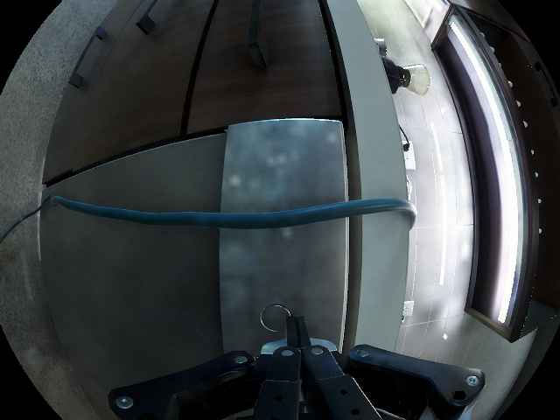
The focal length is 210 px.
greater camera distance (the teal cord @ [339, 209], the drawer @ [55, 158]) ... The drawer.
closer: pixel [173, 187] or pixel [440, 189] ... Pixel [173, 187].
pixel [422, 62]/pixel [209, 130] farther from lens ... Pixel [422, 62].
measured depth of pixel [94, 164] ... 23.0 cm.
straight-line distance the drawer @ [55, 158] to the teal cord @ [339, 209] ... 62.9 cm.
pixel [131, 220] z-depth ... 11.9 cm.
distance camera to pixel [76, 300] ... 20.9 cm.
